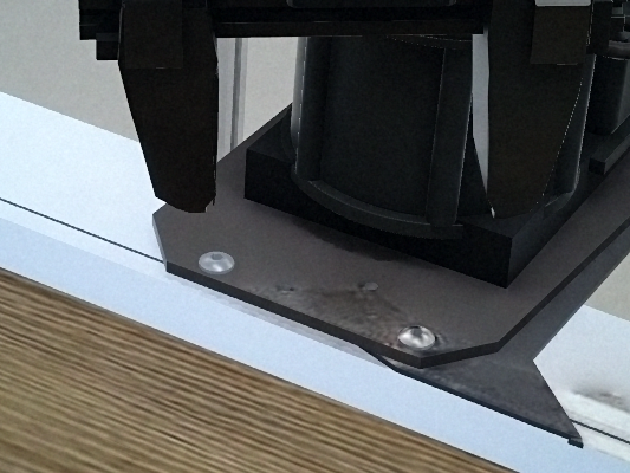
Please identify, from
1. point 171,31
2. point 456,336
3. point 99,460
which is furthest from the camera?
point 456,336

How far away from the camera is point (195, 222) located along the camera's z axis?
707mm

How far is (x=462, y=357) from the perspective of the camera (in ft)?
2.18

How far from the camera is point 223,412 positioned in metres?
0.62

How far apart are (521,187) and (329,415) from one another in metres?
0.17

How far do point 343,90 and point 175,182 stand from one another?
0.22m

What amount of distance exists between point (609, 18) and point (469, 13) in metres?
0.03

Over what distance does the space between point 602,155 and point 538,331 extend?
7.1 cm

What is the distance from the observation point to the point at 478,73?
462mm

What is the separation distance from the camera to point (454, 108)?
0.66 meters

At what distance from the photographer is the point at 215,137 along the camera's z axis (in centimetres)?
45.2

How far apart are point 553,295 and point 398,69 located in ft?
0.27

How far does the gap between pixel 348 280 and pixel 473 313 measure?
0.04 meters

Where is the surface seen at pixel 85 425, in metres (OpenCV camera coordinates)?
(-0.058, 0.048, 0.612)

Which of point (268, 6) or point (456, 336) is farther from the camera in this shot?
point (456, 336)

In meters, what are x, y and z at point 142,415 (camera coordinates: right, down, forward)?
(-0.044, 0.046, 0.617)

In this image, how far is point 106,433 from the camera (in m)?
0.61

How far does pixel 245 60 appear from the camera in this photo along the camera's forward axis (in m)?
1.23

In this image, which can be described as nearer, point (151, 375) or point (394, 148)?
point (151, 375)

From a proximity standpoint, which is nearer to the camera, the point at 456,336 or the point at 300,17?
the point at 300,17

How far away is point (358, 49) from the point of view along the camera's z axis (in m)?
0.67

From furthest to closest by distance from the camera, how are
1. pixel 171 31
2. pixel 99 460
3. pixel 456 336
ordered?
pixel 456 336
pixel 99 460
pixel 171 31

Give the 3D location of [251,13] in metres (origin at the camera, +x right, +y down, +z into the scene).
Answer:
(-0.012, -0.041, 0.445)
